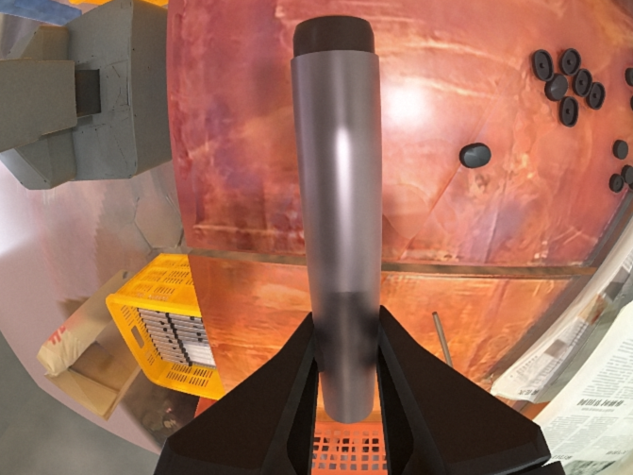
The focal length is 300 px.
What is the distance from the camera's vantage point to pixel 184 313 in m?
0.739

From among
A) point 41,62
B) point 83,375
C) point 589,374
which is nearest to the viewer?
point 589,374

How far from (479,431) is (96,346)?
130.0cm

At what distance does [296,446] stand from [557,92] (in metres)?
0.223

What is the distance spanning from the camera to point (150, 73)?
24.45 inches

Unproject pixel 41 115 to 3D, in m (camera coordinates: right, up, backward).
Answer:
(-0.597, 0.249, -0.403)

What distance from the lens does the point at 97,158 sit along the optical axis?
661 mm

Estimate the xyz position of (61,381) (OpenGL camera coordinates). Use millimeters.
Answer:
(-1101, -626, -838)

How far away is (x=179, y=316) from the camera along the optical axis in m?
0.879

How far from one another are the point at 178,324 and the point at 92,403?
23.50 inches

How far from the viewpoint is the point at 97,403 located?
84.7 cm

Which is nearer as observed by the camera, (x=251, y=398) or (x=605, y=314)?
(x=251, y=398)

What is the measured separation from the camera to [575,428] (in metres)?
0.191

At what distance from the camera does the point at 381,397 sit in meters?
0.089

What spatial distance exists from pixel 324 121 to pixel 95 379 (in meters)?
1.259

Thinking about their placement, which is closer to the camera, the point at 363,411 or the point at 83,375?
the point at 363,411

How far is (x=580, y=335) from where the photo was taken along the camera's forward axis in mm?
185

